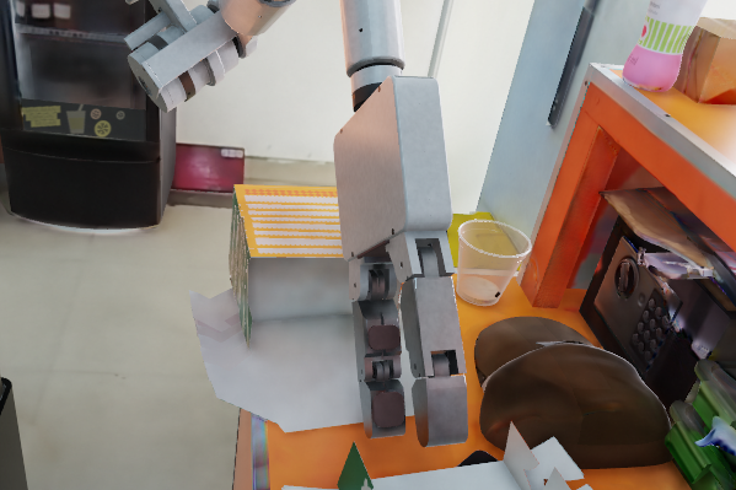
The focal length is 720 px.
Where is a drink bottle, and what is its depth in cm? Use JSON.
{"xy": [670, 27], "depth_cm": 73.5}
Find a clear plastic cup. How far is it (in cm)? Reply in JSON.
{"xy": [494, 246], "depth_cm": 97.4}
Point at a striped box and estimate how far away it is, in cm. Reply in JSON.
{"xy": [288, 236], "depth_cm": 80.9}
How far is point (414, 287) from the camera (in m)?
0.551
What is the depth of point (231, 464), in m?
1.842
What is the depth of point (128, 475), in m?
1.774
